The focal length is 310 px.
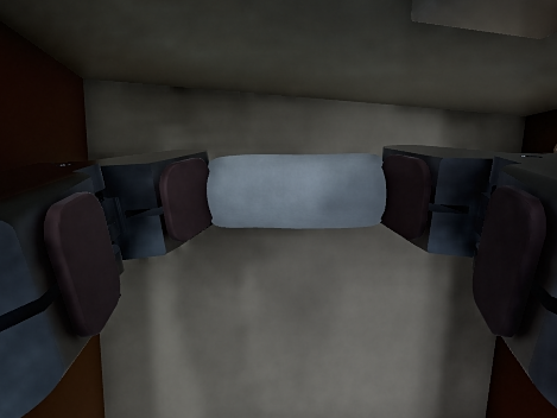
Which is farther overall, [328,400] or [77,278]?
[328,400]

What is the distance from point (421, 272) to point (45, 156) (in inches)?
8.86

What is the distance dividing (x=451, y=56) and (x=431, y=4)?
6.5 cm

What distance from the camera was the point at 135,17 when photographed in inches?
4.26

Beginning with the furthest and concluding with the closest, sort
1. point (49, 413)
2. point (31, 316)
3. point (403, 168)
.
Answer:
point (49, 413)
point (403, 168)
point (31, 316)

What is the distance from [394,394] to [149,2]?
0.265 meters

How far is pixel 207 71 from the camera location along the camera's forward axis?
15.5cm

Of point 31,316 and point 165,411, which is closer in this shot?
point 31,316

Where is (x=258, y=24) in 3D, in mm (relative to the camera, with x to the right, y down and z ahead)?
(-6, -61, 109)

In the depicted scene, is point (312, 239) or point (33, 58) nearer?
point (33, 58)

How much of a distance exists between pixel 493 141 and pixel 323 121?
0.404 feet

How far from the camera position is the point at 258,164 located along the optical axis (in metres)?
0.133

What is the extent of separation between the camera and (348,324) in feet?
0.677

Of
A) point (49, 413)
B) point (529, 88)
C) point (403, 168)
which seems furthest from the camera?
point (529, 88)

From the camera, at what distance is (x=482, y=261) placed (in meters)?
0.070

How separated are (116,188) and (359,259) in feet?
0.503

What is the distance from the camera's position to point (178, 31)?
116 millimetres

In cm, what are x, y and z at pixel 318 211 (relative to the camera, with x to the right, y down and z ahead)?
(1.8, 0.2, 13.0)

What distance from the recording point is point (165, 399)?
193mm

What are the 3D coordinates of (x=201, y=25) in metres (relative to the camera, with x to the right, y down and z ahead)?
(-0.026, -0.062, 0.111)

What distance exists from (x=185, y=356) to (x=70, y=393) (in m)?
0.061

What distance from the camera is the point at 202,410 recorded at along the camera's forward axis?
0.196 m

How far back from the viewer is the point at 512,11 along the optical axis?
0.239 ft
